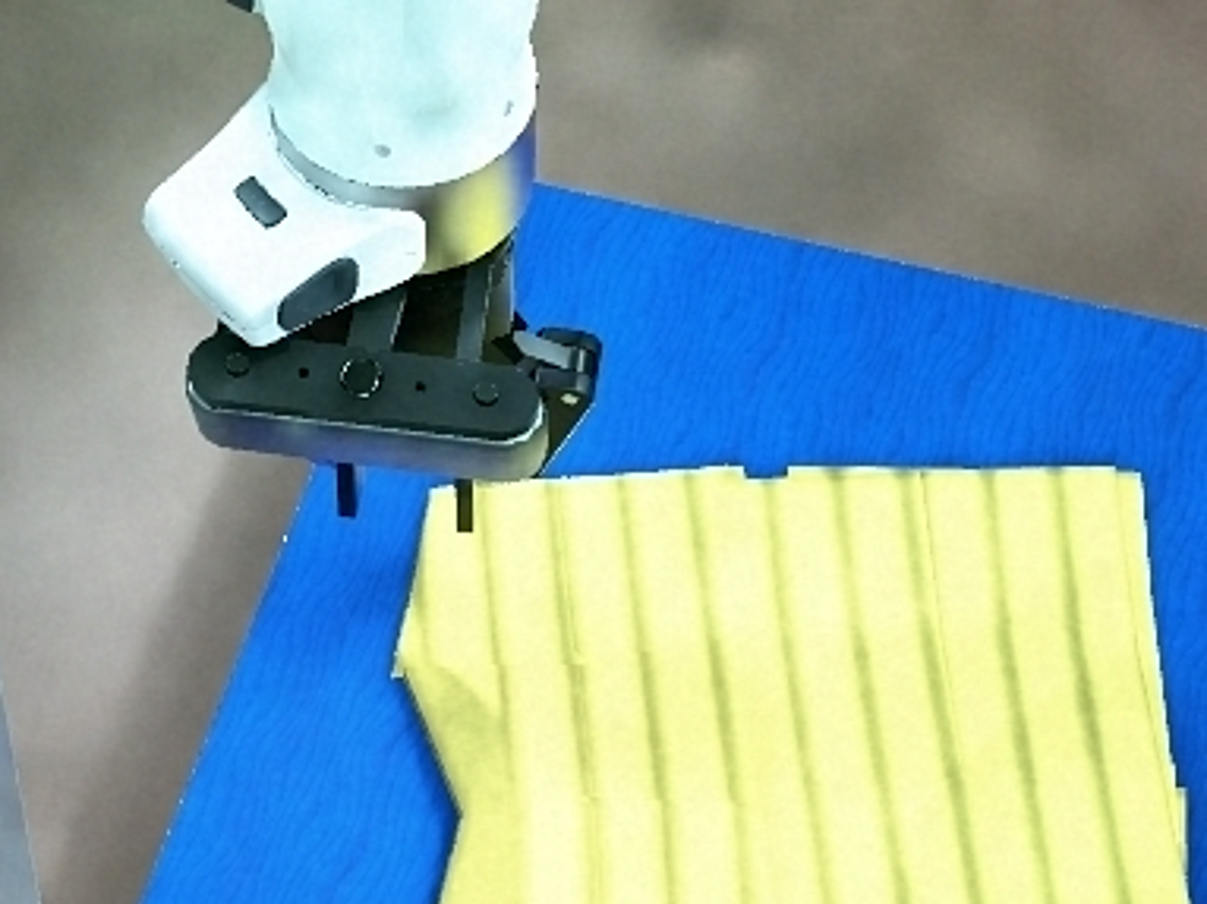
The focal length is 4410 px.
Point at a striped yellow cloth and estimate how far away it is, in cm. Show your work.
Location: (770, 842)
Edges: (435, 757), (1165, 722)
Span in the image = √((1165 - 435)² + (757 - 722)²) = 731 px
True span ≈ 26.7 cm
Depth = focal length · true span / span in the image = 4410 · 26.7 / 731 = 161.1 cm
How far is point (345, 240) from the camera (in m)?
1.428
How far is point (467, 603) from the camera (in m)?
1.655
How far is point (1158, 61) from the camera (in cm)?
194.5
